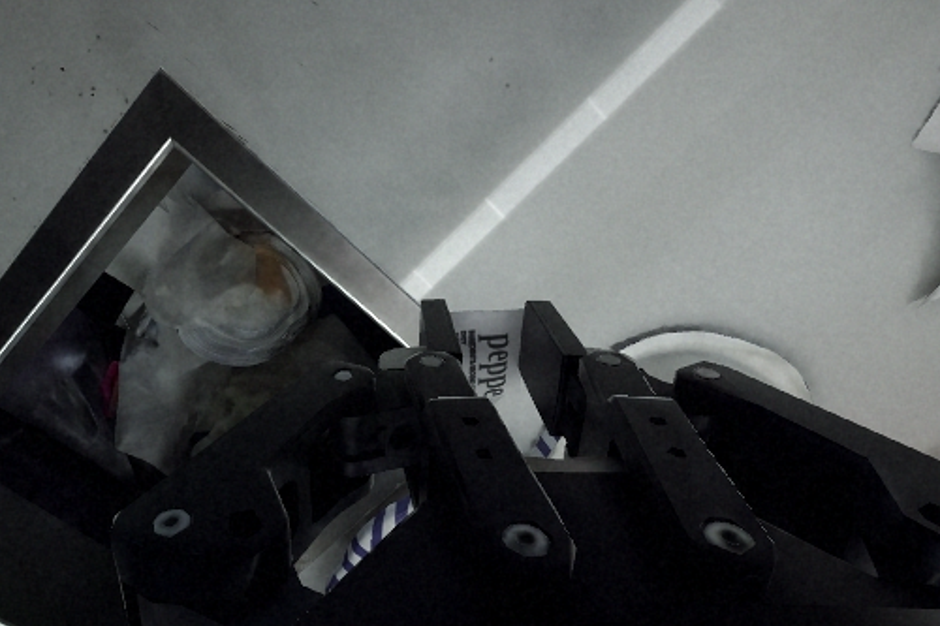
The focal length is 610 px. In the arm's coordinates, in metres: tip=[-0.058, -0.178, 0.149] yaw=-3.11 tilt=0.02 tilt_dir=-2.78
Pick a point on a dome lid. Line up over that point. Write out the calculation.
Dome lid: at (292, 297)
Where the gripper would land: (445, 254)
Error right in the picture ≈ -0.083 m
Error up in the picture ≈ -0.083 m
Picture right, in the arm's axes = (cos(yaw), sin(yaw)) = (cos(-3.11), sin(-3.11)) = (-1.000, -0.032)
Picture up, in the arm's axes = (-sin(yaw), cos(yaw)) = (0.032, -1.000)
Move = error right × picture right + error up × picture up = -0.083 × (-1.000, -0.032) + (-0.083) × (0.032, -1.000) = (0.080, 0.086) m
Goal = tip + move = (-0.058, -0.178) + (0.080, 0.086) = (0.022, -0.092) m
Distance to move = √(0.080² + 0.086²) = 0.117 m
Lined up already (within 0.02 m)? 0.117 ≥ 0.02, so no
